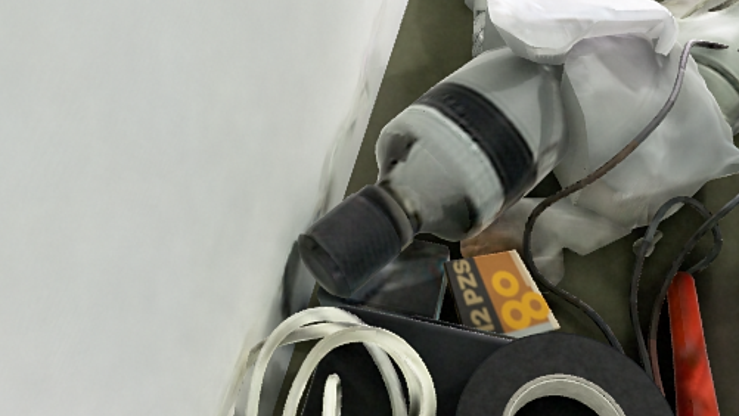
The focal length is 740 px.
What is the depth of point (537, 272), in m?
0.37
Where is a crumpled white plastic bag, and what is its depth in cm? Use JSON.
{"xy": [643, 53], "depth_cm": 36.9}
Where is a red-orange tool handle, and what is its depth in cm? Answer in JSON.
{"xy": [692, 379], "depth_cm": 32.7}
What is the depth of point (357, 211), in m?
0.34
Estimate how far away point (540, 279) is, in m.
0.37
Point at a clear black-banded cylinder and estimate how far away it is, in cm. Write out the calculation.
Pixel: (453, 167)
Opposite edges: (436, 85), (525, 194)
Size in the image = sqrt((525 - 436)^2 + (194 - 85)^2) = 141 px
Physical size: about 7.0 cm
Depth = focal length * physical size / size in the image = 740 * 7.0 / 141 = 36.7 cm
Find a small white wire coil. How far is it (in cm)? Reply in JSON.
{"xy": [424, 406], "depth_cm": 26.5}
